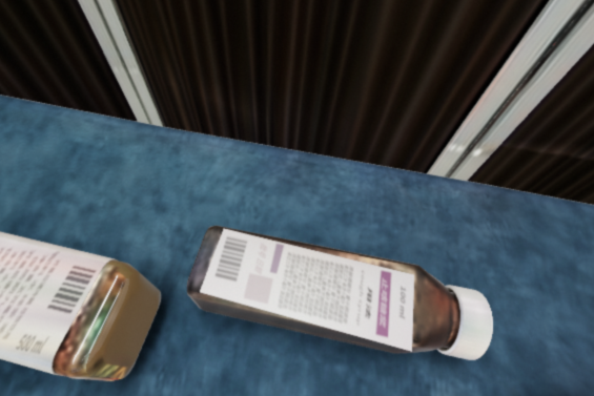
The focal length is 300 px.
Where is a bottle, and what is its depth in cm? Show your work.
Location: (31, 286)
Edge pixels: (25, 366), (54, 244)
Size in the image = sqrt((54 - 25)**2 + (366 - 244)**2) = 125 px
Physical size ~ 5.7 cm
Distance from the camera = focal length * physical size / size in the image = 300 * 5.7 / 125 = 13.7 cm
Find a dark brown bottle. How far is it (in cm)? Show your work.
Location: (331, 290)
Edge pixels: (193, 266), (460, 319)
Size in the image = sqrt((460 - 193)**2 + (319 - 266)**2) = 272 px
Physical size ~ 14.2 cm
Distance from the camera = focal length * physical size / size in the image = 300 * 14.2 / 272 = 15.7 cm
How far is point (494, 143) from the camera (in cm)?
32.5
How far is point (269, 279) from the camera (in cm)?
16.1
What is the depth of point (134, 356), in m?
0.17
